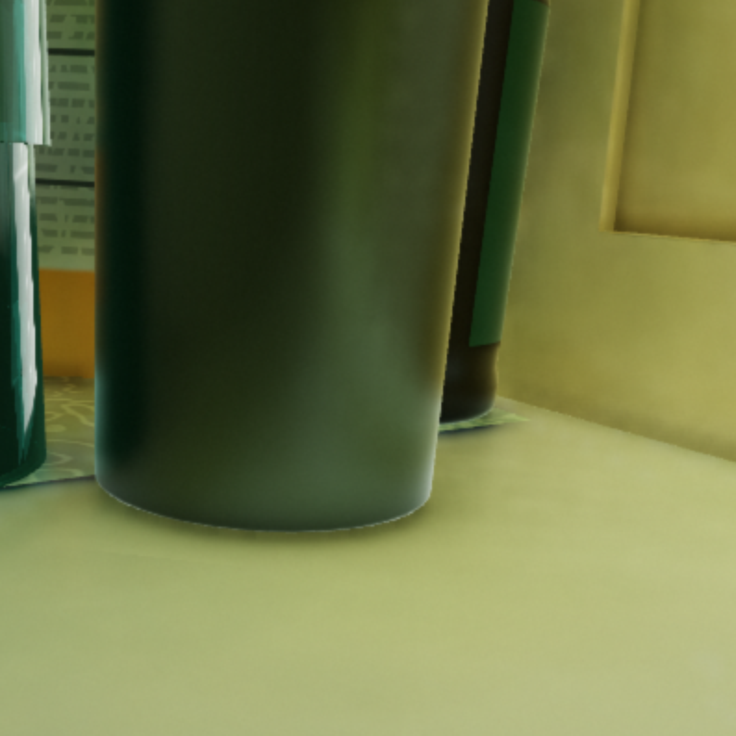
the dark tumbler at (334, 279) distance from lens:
19.5 centimetres
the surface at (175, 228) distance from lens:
19.4 centimetres
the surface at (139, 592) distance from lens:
17.1 centimetres
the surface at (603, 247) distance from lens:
32.8 centimetres
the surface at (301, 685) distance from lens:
14.4 centimetres
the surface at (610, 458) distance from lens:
28.5 centimetres
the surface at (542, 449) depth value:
28.9 centimetres
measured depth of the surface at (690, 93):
31.2 centimetres
